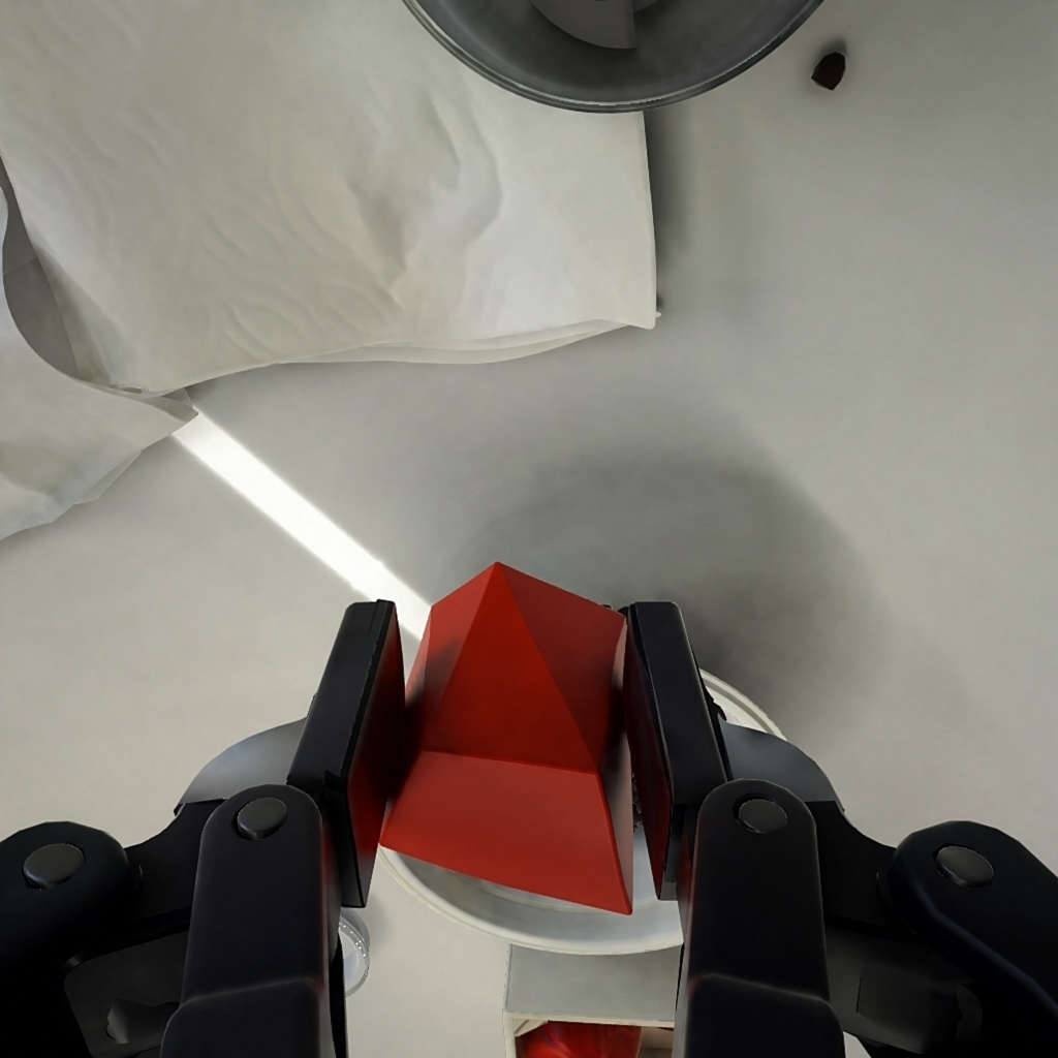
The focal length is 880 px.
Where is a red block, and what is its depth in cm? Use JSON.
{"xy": [481, 737], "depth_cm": 11.4}
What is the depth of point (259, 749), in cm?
10.3
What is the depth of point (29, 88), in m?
0.23
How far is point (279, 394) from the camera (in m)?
0.29
